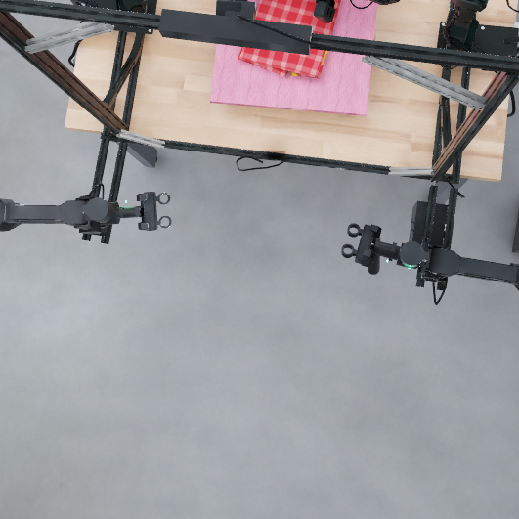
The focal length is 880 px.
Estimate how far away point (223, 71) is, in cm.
239.8
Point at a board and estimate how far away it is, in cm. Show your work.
Location: (228, 78)
Opposite edges: (213, 71), (369, 85)
Size in pixels = sqrt((369 - 213)**2 + (85 - 71)**2) = 157 px
Real size ~ 42.3 cm
Depth = focal length * real size / size in pixels = 880 * 42.3 / 157 = 237.1 cm
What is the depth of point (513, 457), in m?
3.083
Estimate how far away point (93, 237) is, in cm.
337.7
